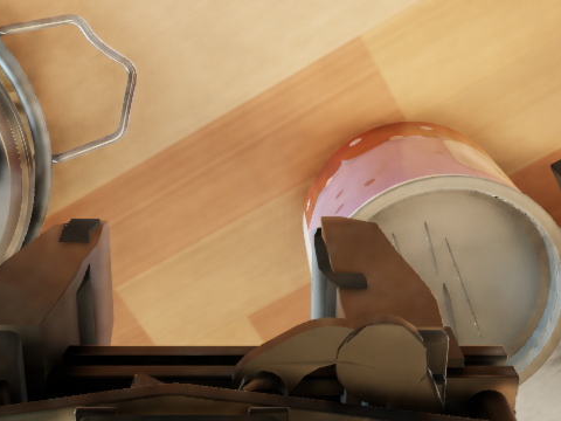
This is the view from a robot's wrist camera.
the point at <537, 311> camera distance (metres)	0.220
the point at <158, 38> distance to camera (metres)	0.240
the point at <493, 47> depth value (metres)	0.244
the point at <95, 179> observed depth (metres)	0.254
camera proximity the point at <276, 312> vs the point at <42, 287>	point at <42, 287>
